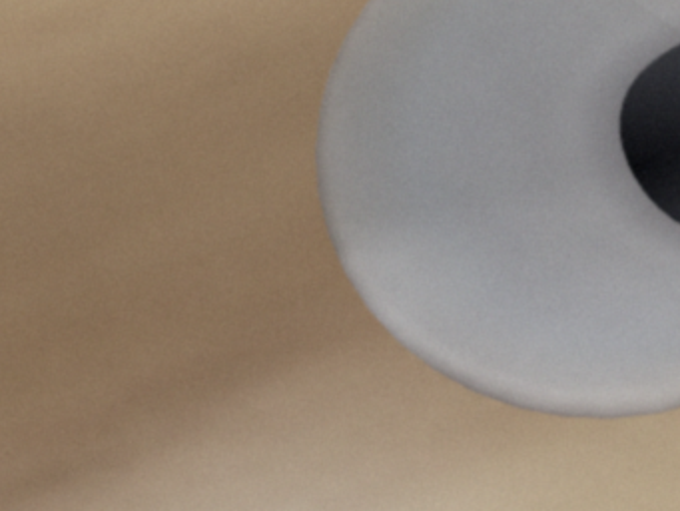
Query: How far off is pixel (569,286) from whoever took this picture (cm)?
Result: Around 21.7 cm.
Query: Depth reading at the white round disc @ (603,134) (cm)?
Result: Around 22.3 cm.
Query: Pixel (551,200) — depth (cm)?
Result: Around 22.1 cm.
